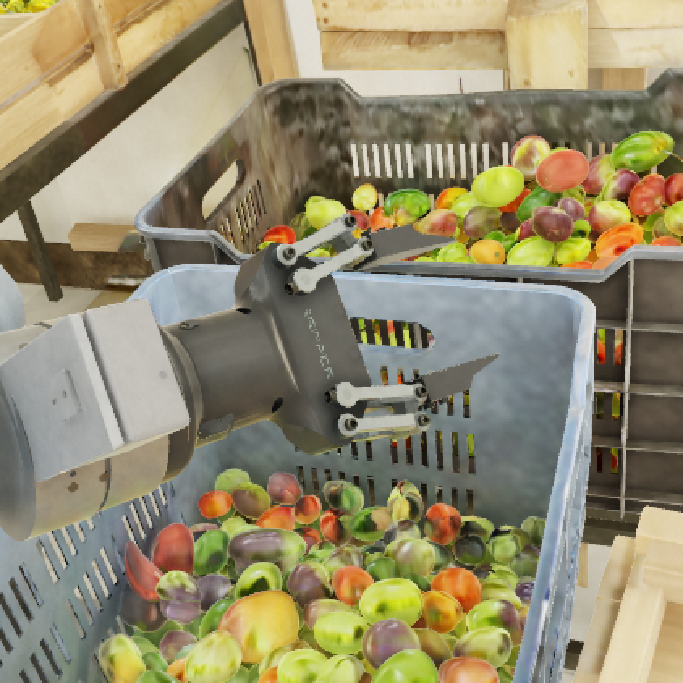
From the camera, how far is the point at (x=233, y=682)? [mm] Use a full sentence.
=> In this image, the depth of the point at (x=233, y=682) is roughly 805 mm.
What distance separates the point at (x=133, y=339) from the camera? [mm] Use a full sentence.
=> The camera sees the point at (x=133, y=339) at a depth of 301 mm.
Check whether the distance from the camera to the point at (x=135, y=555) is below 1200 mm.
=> yes
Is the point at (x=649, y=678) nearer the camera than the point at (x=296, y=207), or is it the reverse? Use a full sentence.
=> Between the point at (x=649, y=678) and the point at (x=296, y=207), the one closer to the camera is the point at (x=649, y=678).
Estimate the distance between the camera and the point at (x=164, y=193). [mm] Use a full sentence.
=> The z-distance from the camera to the point at (x=164, y=193) is 1041 mm.
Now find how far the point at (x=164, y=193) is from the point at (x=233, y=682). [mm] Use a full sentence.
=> Between the point at (x=233, y=682) and the point at (x=164, y=193), the distance is 498 mm.
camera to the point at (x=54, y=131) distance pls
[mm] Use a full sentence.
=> Looking through the camera, the point at (x=54, y=131) is about 1484 mm away.
